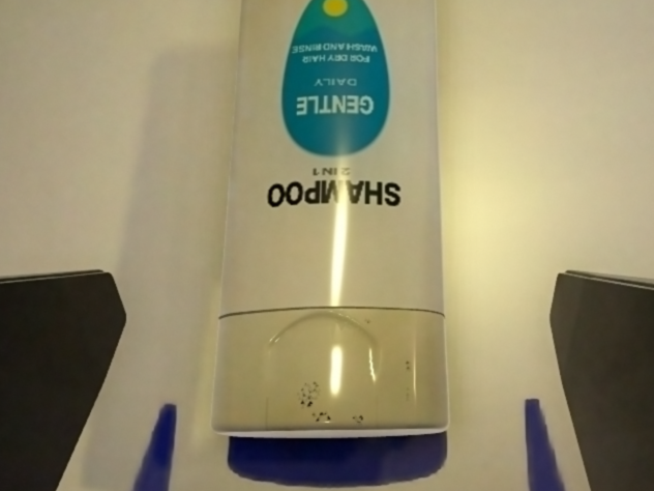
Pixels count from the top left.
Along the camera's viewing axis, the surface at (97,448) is 7 in out.
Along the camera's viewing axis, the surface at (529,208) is 7 in out.
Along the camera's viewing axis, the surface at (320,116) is 6 in out.
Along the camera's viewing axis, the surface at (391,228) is 6 in out.
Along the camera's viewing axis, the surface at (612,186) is 7 in out.
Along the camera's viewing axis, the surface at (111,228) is 7 in out.
